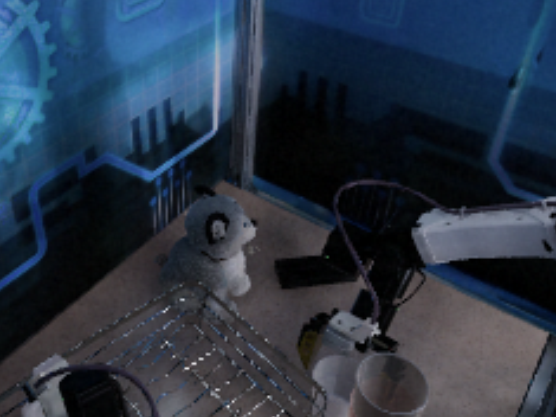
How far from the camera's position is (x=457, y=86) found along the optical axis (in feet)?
3.61

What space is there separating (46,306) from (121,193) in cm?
23.8

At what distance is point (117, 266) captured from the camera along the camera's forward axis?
1217 millimetres

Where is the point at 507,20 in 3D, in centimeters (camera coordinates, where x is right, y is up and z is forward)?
(34.4, 29.3, 99.8)

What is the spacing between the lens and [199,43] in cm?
115.4

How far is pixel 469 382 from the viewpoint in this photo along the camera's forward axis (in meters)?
1.10

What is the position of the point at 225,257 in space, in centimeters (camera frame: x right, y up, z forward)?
(-9.2, -7.6, 105.9)

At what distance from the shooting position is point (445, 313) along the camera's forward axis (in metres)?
1.20

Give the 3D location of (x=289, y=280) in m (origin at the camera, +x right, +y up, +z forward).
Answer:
(0.014, -0.128, 1.197)

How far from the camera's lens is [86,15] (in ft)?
2.90

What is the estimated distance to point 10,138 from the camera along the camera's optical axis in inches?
33.61

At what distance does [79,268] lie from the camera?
1.11 m

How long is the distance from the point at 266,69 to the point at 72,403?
81.8cm

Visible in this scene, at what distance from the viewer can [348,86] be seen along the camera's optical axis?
1.21 meters
